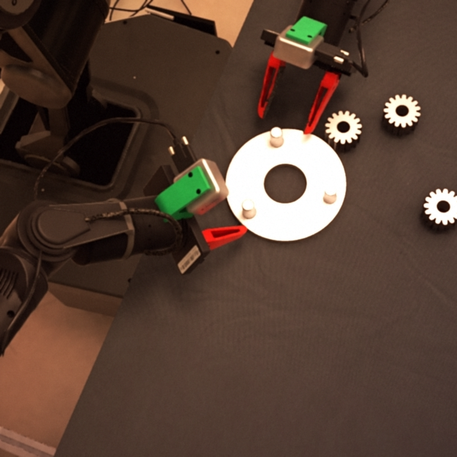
Q: Tell me how far into the scene the silver carrier plate at pixel x=319, y=213 sits, measured from the camera. I need it in cm. Return JSON.
A: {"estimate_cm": 93.3}
Q: Measure the width of the silver carrier plate at pixel x=319, y=213 from the image. I need it in cm. Return JSON.
A: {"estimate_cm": 13.7}
